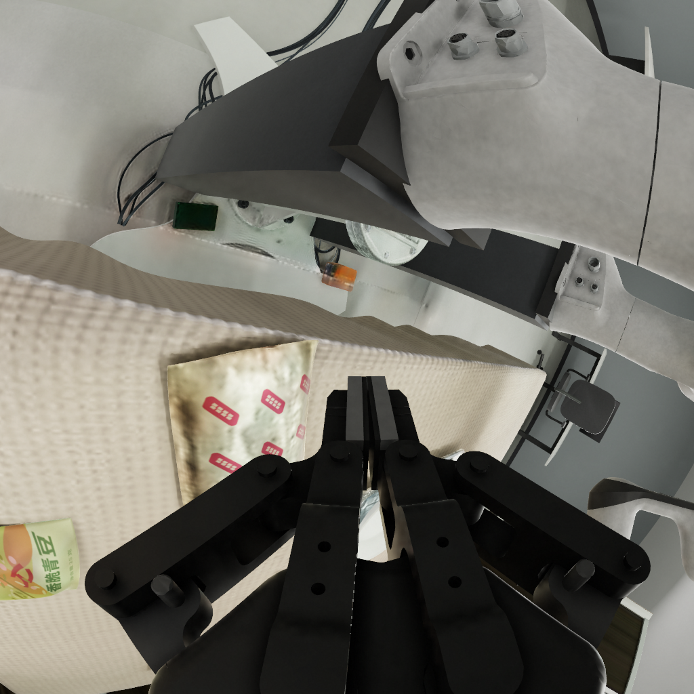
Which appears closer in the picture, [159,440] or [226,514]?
[226,514]

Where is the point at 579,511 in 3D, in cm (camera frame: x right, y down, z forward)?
(5.6, 3.9, 6.2)

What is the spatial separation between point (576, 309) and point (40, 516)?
715 mm

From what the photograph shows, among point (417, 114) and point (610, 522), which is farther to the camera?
point (610, 522)

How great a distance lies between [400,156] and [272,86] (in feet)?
0.728

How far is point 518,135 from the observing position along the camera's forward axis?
0.415 ft

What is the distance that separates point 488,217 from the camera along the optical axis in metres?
0.184

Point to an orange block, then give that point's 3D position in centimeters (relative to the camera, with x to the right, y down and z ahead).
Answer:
[340,276], at (-2.1, -23.3, 111.8)

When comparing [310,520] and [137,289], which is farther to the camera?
[137,289]

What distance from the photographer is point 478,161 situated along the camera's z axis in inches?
5.98

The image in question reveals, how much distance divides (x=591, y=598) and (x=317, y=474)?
0.073 m

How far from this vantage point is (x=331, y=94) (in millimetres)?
204

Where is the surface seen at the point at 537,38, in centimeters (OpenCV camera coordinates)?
(10.0, -16.2, 10.6)

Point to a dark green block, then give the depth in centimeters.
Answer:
[202, 220], 75.8 centimeters

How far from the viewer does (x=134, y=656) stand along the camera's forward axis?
9.44 inches

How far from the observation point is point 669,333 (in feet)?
1.248

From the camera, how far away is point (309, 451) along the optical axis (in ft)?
0.909

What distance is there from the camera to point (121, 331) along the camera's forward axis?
0.141 meters

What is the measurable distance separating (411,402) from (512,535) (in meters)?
0.278
